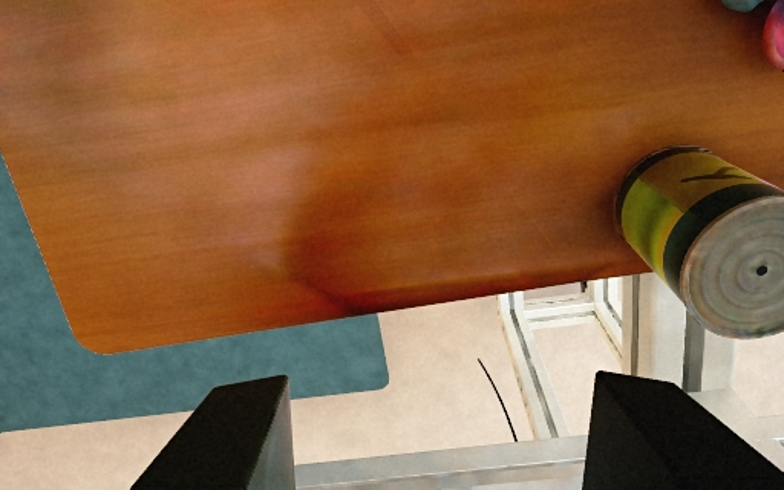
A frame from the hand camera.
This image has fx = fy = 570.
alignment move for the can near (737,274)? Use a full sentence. In the wrist camera view, aligning the jaws with the can near (737,274) takes a move of 8.6 centimeters right and 0.6 centimeters up.
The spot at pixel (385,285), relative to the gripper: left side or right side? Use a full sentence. For alignment with the spot at pixel (385,285), the direction of travel is left.
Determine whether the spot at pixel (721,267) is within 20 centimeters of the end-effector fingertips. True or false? True.
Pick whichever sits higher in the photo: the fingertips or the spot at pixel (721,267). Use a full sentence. The spot at pixel (721,267) is higher in the photo.
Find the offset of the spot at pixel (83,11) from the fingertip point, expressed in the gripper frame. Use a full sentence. The TCP reaches the spot at pixel (83,11) after a tool-frame translation of 10.9 centimeters left, 7.8 centimeters up and 11.8 centimeters forward.
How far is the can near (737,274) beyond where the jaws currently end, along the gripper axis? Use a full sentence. Depth-wise, along the approach, the can near (737,274) lies in front of the fingers by 6.4 centimeters.
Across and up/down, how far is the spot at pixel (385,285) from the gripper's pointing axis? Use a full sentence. The alignment correction needed for the spot at pixel (385,285) in the gripper's frame is 1.1 centimeters left and 2.1 centimeters down.
